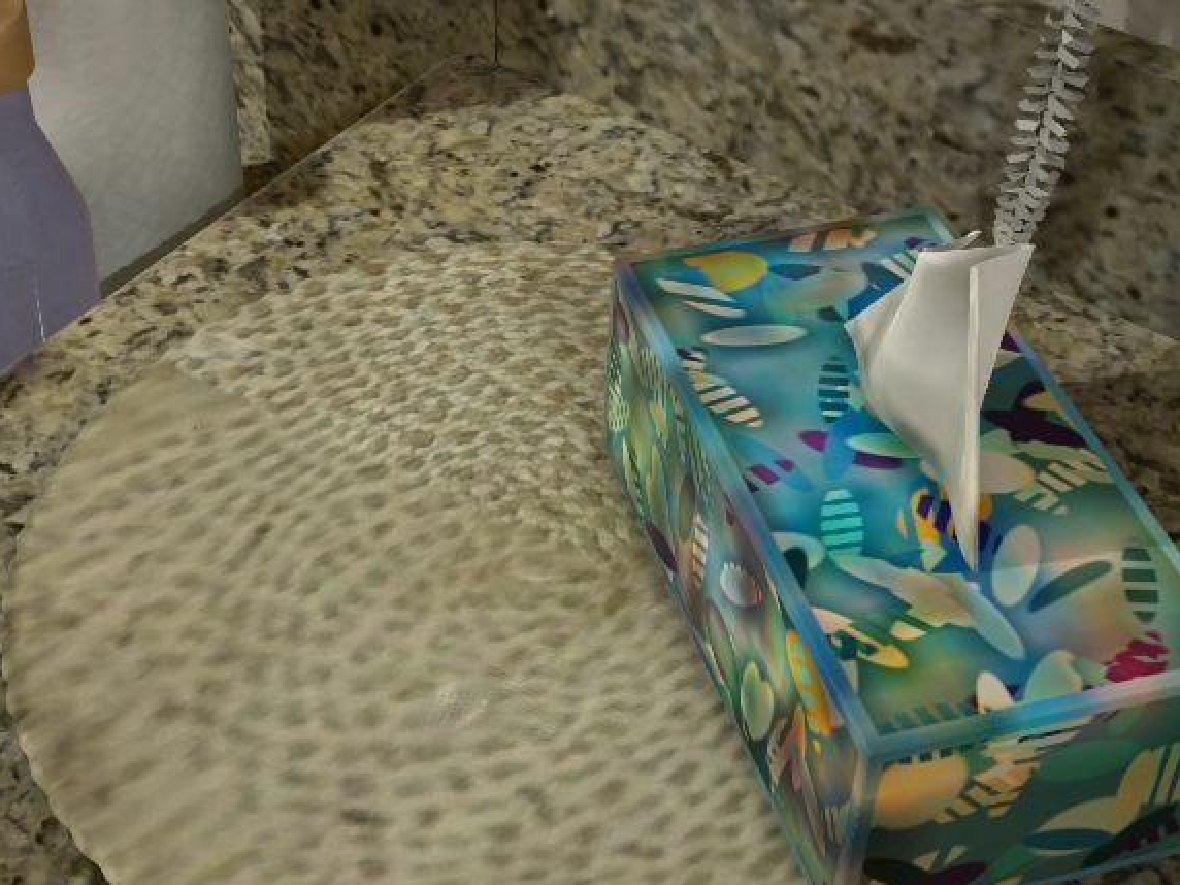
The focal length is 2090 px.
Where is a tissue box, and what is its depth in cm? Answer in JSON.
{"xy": [997, 710], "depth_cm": 56.9}
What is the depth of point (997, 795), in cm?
58.9
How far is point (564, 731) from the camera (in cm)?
67.4
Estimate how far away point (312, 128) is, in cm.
107.7
